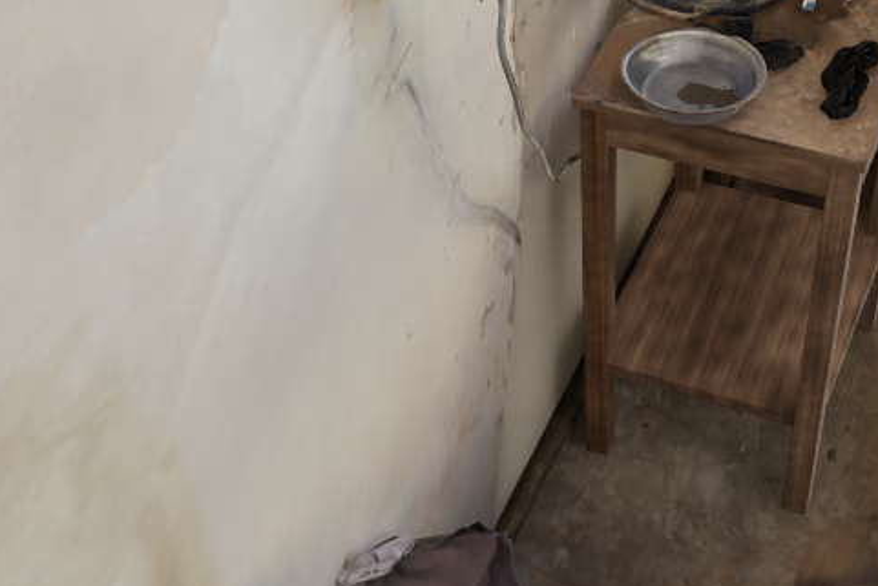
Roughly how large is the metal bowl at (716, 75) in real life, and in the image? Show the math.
True size ~ 18.7 cm
Edges: (622, 76), (766, 76)
Size in pixels = 766 - 622 = 144 px
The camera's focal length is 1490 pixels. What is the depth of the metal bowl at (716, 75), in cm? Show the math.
Distance from the camera = focal length * true size / size in pixels = 1490 * 18.7 / 144 = 193.5 cm
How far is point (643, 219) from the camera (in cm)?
279.7
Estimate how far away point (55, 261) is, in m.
1.10
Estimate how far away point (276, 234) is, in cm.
141.4
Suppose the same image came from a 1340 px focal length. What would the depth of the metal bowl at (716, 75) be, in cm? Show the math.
Distance from the camera = focal length * true size / size in pixels = 1340 * 18.7 / 144 = 174.0 cm
